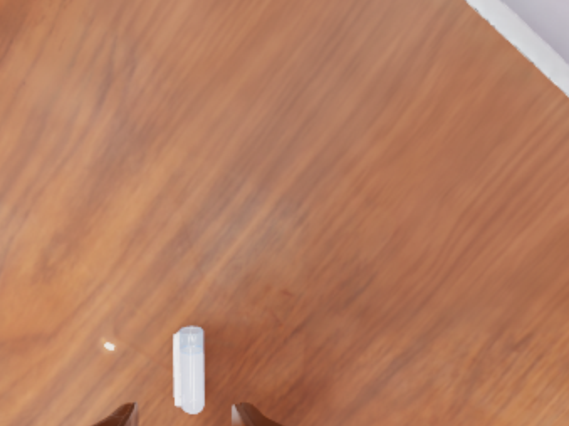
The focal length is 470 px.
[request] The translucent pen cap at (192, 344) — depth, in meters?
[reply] 0.213 meters
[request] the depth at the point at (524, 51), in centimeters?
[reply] 25.9 centimeters
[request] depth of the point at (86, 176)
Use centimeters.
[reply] 20.8 centimeters
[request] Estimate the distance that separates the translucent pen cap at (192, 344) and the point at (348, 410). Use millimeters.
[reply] 91 millimeters
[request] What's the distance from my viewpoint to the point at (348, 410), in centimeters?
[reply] 24.4 centimeters
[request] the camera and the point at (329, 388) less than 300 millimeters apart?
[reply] yep
